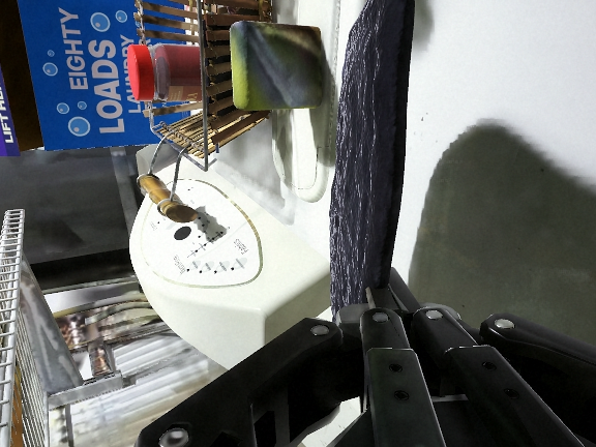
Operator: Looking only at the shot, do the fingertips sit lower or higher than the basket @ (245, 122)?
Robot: Lower.
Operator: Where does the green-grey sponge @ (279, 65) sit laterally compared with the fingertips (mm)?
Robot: 41 mm left.
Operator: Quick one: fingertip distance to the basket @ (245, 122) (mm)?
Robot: 336 mm.
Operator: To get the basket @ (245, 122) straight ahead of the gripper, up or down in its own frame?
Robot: Up.
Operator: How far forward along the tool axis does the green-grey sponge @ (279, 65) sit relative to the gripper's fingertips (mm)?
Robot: 237 mm.
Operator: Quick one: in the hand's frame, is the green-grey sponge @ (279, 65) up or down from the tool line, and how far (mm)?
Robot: 91 mm up.
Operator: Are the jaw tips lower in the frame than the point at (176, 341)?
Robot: No.
